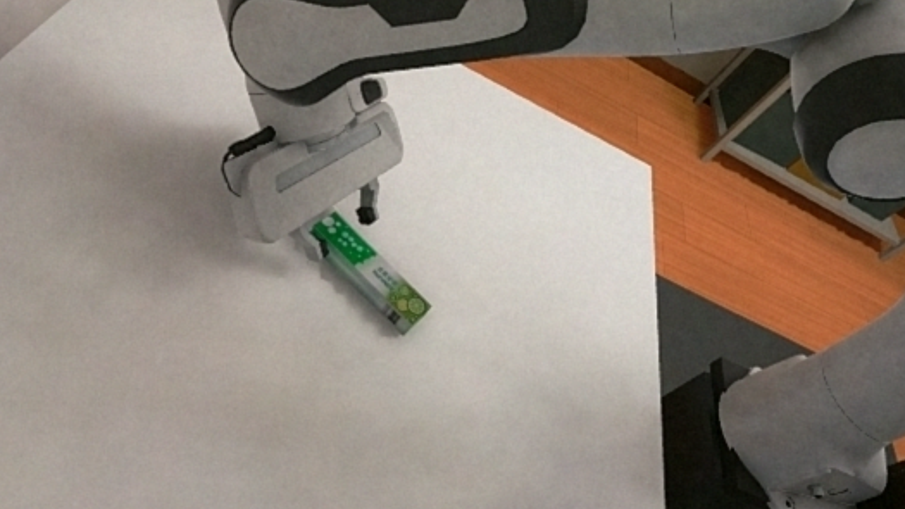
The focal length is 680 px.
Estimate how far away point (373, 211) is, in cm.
70.6
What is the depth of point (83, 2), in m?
0.741
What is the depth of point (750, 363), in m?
2.155
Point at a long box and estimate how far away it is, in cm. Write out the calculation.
Position in the image: (364, 271)
Endpoints: (318, 222), (418, 322)
Apparent size = sqrt((418 - 318)^2 + (322 - 222)^2) = 141 px
Actual size ≈ 14.2 cm
Depth = focal length * actual size / apparent size = 680 * 14.2 / 141 = 68.5 cm
